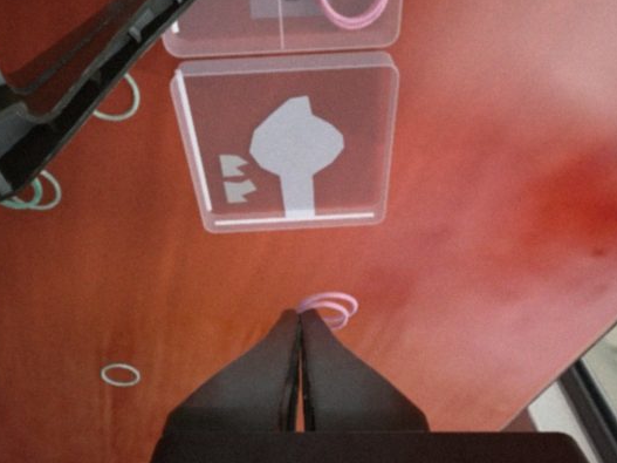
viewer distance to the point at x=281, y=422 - 8 centimeters.
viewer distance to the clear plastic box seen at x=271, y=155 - 17 centimeters.
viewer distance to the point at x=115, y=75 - 10 centimeters.
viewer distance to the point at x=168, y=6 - 11 centimeters.
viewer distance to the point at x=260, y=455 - 7 centimeters.
